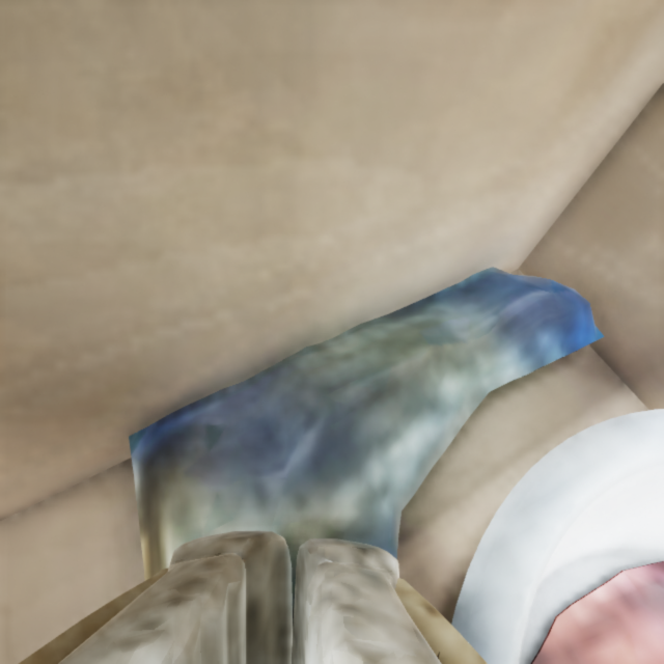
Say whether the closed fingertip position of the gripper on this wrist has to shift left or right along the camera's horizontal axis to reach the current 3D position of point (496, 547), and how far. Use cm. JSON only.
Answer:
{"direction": "right", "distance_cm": 3.6}

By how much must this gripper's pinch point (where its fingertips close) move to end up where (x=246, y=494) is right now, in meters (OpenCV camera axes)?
(-0.012, -0.009, 0.015)

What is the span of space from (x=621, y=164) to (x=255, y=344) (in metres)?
0.119

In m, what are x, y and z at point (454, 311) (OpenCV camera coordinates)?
(0.039, -0.006, 0.123)

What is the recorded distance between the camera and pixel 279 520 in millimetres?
80

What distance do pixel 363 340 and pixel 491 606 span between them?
0.211ft

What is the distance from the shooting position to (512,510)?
0.236ft

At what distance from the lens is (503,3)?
0.054 m

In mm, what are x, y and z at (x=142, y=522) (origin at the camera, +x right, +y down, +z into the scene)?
(-46, 46, 92)

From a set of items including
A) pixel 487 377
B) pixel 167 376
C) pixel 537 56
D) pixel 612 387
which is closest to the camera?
pixel 537 56

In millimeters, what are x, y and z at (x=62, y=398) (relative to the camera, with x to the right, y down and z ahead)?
(-52, 13, 75)

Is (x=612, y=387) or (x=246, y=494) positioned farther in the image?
(x=612, y=387)

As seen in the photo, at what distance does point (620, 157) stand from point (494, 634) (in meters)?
0.127

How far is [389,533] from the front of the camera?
0.288 feet

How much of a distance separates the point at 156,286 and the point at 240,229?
0.017m

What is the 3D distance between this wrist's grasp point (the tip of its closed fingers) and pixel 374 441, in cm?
3.3

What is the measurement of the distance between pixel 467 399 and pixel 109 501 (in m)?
0.106

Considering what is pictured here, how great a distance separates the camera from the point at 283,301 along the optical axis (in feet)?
0.287

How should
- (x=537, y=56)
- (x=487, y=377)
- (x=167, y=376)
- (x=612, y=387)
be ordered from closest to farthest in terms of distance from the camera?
(x=537, y=56) → (x=167, y=376) → (x=487, y=377) → (x=612, y=387)

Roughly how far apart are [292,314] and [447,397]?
0.159ft

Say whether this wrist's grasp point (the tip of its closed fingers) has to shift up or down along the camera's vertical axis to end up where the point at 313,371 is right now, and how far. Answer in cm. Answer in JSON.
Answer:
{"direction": "up", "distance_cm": 3.4}

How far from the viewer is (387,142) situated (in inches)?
2.52

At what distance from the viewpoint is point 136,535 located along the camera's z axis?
0.344ft

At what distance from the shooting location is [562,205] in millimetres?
131

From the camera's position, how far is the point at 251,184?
0.185 feet

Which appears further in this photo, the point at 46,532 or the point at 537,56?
the point at 46,532

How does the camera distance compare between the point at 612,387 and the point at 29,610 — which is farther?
the point at 612,387
